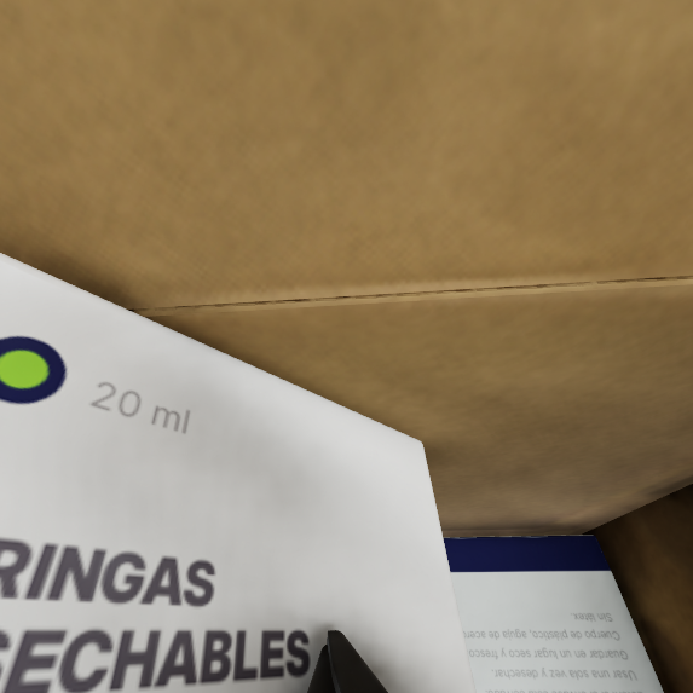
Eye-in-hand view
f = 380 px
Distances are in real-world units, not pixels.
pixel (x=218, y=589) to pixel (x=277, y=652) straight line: 0.7 inches
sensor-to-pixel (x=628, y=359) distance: 4.7 inches
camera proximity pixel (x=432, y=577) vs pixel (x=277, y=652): pixel (x=277, y=652)
